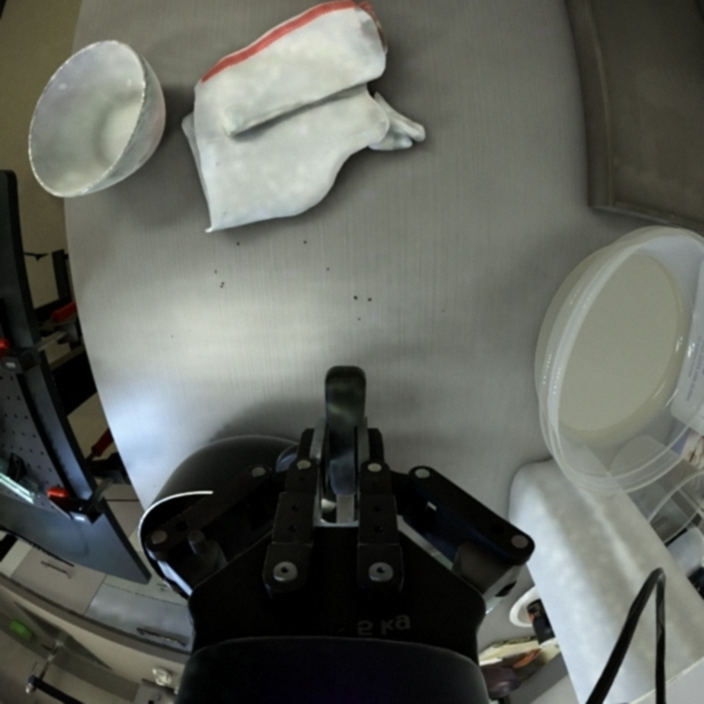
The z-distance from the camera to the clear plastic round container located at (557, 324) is 23.9 centimeters.
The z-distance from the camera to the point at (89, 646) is 73.7 centimeters.
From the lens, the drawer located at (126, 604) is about 81.5 centimeters away.
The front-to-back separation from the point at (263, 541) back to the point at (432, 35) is 11.2 centimeters.
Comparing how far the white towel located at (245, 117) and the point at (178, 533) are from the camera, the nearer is the point at (178, 533).
